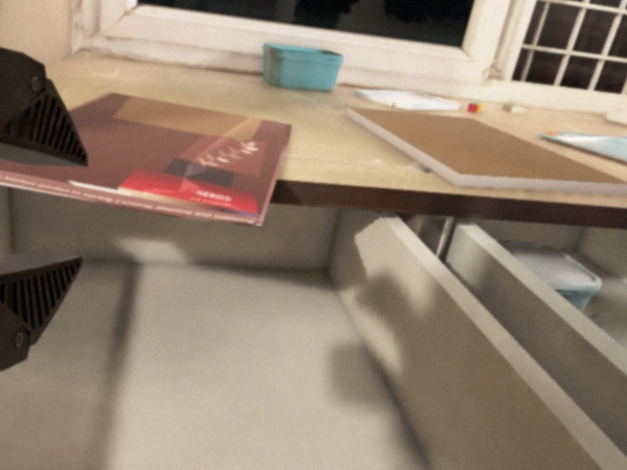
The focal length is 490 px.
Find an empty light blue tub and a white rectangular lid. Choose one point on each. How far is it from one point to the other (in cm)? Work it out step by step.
Empty light blue tub: at (310, 75), depth ≈ 83.5 cm
White rectangular lid: at (405, 96), depth ≈ 93.1 cm
Gap in the image plane ≈ 19.3 cm
Depth gap = 93.1 - 83.5 = 9.6 cm
Total distance = √(gap in the image plane² + depth gap²) = √(19.3² + 9.6²) = 21.6 cm
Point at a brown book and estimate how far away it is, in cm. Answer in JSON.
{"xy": [506, 162], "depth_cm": 50.6}
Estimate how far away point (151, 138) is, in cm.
44.0
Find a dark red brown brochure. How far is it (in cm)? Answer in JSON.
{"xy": [183, 143], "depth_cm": 43.9}
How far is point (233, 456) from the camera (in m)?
0.321
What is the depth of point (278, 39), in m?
0.913
